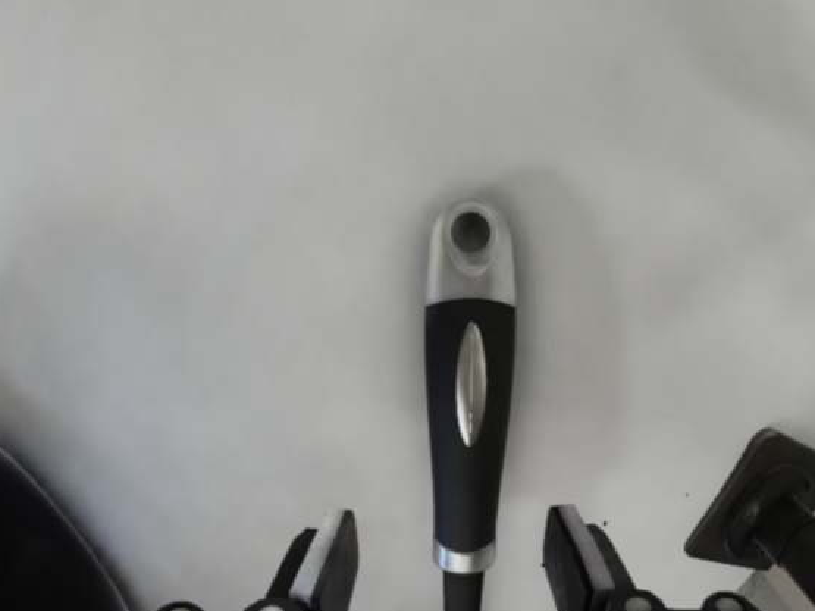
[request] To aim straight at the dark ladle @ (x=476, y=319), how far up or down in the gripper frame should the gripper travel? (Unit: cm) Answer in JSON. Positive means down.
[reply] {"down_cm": -5.5}
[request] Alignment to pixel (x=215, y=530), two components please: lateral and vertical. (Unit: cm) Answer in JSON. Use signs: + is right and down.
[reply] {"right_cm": -11.5, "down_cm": 5.5}
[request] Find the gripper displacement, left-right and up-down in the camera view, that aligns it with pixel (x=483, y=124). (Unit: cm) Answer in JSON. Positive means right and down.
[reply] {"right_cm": 1.2, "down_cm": -12.0}
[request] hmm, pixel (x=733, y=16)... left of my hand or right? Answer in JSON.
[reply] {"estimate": "right"}
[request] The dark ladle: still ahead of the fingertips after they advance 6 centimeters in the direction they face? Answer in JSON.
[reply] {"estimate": false}
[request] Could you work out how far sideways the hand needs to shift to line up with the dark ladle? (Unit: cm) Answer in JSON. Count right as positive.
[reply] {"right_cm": 0.8}
